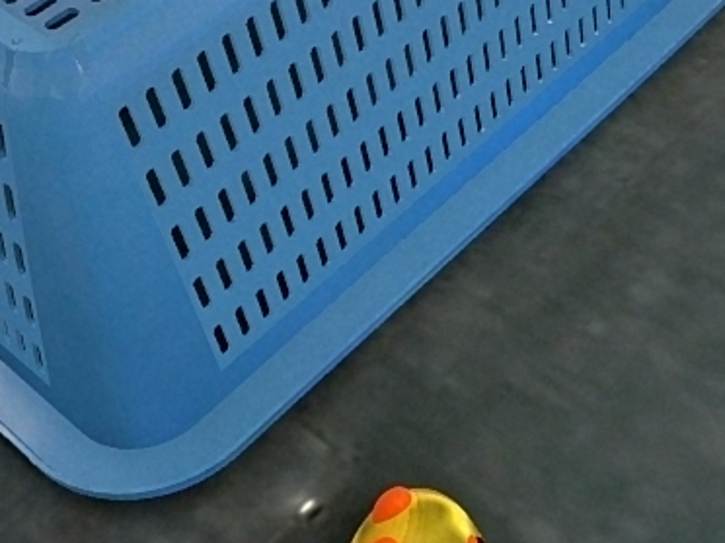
Relative to the camera, the surface at column 125, row 417 sits at a depth of 26.6cm.
Measured in 3D, the distance from the yellow toy chick at column 414, row 542 to the blue basket at column 149, row 347 is 8.2cm.
The nearer to the camera, of the yellow toy chick at column 414, row 542 and the blue basket at column 149, row 347, is the yellow toy chick.
The estimated distance from the surface at column 190, row 127 to the surface at column 410, row 312 is 9.2cm.
